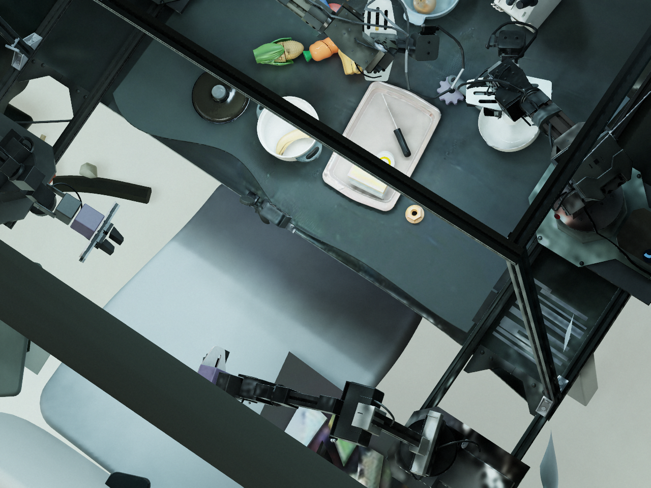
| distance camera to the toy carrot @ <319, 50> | 3.7 m |
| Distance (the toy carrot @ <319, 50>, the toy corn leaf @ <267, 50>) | 0.1 m |
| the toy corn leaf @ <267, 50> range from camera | 3.7 m |
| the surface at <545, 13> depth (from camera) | 3.6 m |
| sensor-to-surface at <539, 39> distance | 3.7 m |
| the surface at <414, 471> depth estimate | 3.4 m |
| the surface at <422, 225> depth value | 3.6 m |
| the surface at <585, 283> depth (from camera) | 3.6 m |
